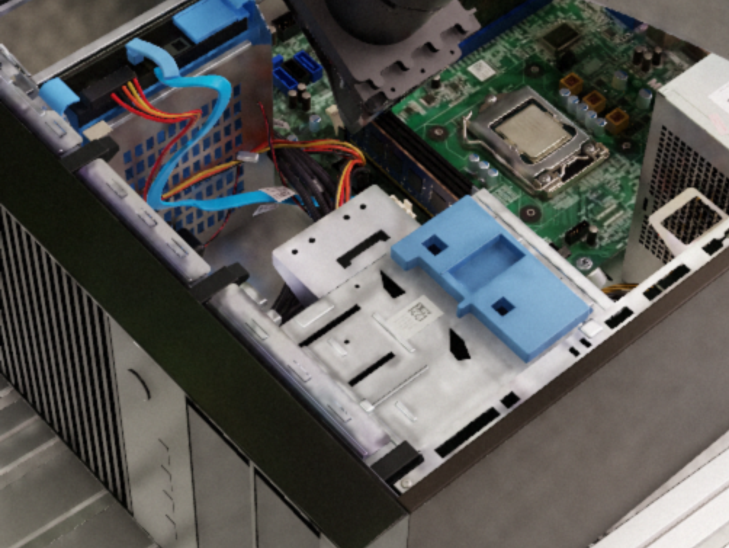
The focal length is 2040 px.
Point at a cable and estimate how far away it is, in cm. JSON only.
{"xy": [135, 108], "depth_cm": 95.5}
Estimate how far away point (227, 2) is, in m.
1.007
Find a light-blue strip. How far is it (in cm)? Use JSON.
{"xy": [169, 71], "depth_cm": 95.4}
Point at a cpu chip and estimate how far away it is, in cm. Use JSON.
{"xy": [530, 144], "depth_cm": 113.4}
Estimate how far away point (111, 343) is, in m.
0.887
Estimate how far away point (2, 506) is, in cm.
99.9
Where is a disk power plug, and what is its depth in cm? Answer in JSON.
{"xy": [99, 90], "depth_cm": 95.8}
